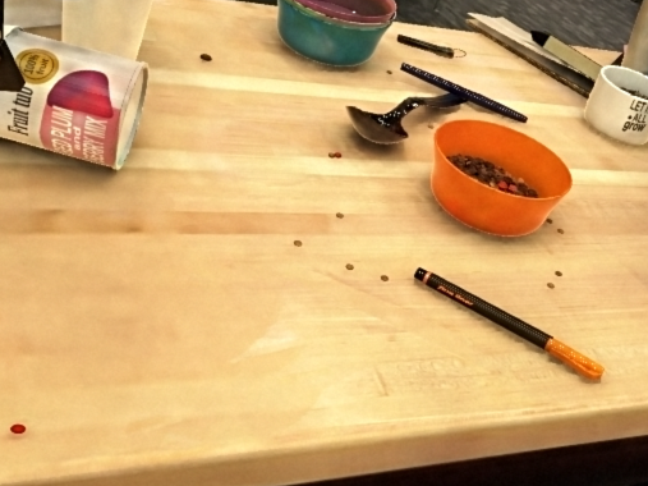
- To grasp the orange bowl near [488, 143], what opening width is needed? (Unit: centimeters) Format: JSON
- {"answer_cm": 10.5}
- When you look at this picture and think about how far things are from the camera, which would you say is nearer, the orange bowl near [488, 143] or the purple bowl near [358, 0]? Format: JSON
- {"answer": "orange bowl"}
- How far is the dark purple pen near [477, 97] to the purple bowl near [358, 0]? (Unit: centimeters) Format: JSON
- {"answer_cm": 16.6}
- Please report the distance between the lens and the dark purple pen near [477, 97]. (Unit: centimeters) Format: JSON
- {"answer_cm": 93.4}
